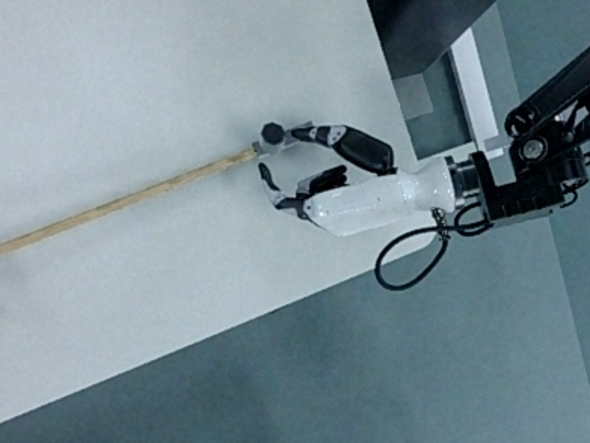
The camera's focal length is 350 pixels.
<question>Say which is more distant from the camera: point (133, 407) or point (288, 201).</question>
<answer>point (133, 407)</answer>
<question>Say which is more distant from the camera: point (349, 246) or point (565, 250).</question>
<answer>point (565, 250)</answer>
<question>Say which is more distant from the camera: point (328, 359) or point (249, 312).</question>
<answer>point (328, 359)</answer>
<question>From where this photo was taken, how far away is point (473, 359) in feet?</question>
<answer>4.2</answer>
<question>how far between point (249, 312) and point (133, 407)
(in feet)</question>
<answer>3.5</answer>
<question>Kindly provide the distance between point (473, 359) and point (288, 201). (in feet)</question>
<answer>4.5</answer>
